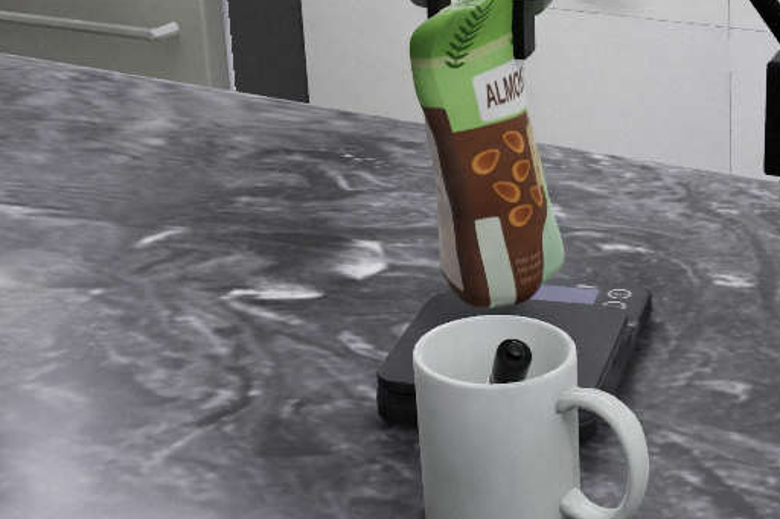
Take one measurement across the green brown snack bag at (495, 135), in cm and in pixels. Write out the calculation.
Actual span ~ 6.4 cm
Edge pixels: (429, 148), (533, 128)
Span in the image = sqrt((533 - 429)**2 + (148 - 128)**2) = 106 px
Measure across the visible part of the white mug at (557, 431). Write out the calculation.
Actual span ~ 11.1 cm
Edge pixels: (418, 442), (639, 425)
Span in the image = sqrt((639 - 418)**2 + (442 - 425)**2) = 222 px
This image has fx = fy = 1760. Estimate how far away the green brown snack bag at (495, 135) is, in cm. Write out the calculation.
Distance = focal length * actual span / span in the image = 1760 * 6.4 / 106 = 106.3 cm
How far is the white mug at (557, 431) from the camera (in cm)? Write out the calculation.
Distance = focal length * actual span / span in the image = 1760 * 11.1 / 222 = 88.0 cm
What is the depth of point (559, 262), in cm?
104.3
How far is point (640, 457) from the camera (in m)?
0.846
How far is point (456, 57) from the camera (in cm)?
95.6
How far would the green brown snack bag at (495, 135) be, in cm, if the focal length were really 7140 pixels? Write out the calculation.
Distance = focal length * actual span / span in the image = 7140 * 6.4 / 106 = 431.1 cm
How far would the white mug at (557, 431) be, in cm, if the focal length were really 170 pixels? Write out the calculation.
Distance = focal length * actual span / span in the image = 170 * 11.1 / 222 = 8.5 cm
